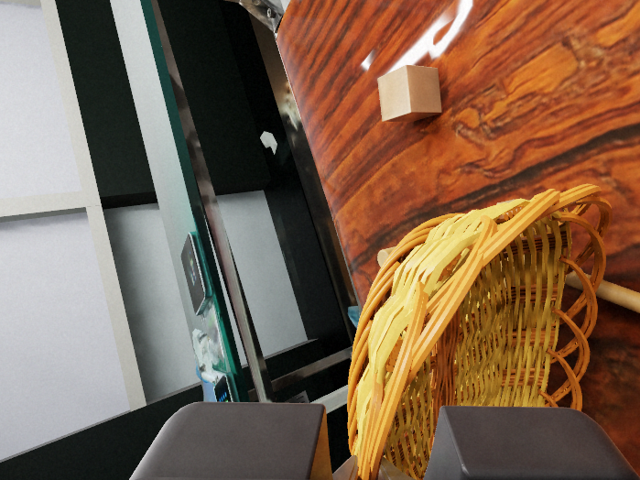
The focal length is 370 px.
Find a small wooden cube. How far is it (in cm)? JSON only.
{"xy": [415, 97], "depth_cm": 23.8}
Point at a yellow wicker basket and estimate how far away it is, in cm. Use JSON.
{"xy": [417, 322], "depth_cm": 10.1}
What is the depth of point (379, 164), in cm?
31.8
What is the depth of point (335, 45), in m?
0.338
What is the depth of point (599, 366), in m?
0.199
